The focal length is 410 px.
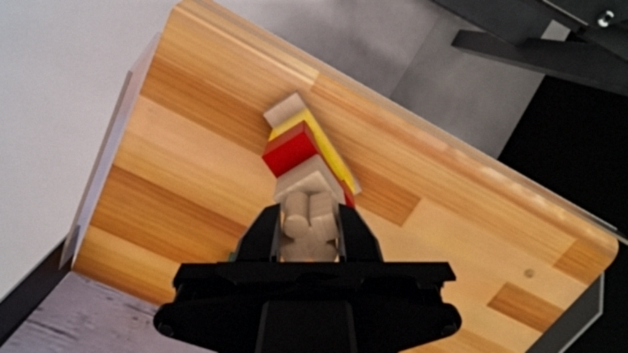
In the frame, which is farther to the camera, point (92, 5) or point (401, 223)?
point (92, 5)

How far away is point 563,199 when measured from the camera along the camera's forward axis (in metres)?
0.34

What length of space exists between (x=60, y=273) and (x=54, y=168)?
34.66 inches

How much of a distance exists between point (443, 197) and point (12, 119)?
1.11 meters

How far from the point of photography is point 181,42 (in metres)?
0.28

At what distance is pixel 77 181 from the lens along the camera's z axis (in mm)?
1081

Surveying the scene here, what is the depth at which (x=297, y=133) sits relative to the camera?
9.11 inches

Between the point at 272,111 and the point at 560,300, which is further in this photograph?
the point at 560,300

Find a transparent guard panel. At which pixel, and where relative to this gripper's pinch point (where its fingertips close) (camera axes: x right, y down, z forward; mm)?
(592, 222), offset (210, 11, 106)

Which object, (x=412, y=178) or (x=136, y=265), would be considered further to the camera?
(x=136, y=265)

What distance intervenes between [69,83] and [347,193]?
0.98m

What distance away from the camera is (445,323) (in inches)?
5.29

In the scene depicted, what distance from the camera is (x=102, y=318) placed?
329 mm

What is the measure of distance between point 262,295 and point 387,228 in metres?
0.22

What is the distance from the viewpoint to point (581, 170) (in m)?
0.76

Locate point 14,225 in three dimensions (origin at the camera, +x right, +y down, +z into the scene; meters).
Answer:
(-0.833, 0.137, 1.131)

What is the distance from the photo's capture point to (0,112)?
39.81 inches

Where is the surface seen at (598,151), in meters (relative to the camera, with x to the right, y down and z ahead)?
(0.517, -0.046, 0.738)
